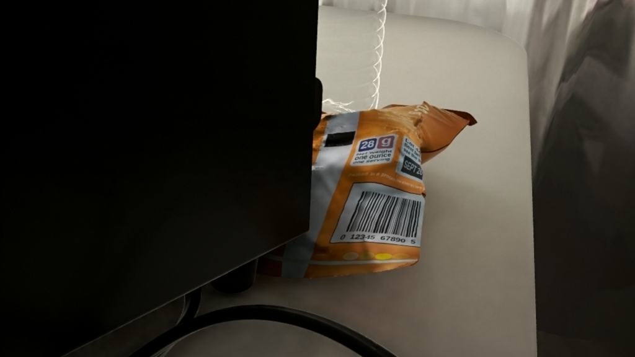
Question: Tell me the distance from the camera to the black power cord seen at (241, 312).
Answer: 19.7cm

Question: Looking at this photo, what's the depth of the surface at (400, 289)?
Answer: 27.1cm

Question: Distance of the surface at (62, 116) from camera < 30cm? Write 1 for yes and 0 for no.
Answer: 1

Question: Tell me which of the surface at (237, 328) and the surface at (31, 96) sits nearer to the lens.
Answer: The surface at (31, 96)

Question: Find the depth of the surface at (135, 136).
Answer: 18.8cm

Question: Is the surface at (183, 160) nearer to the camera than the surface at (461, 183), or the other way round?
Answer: The surface at (183, 160)

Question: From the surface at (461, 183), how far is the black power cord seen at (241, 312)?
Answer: 18.1cm

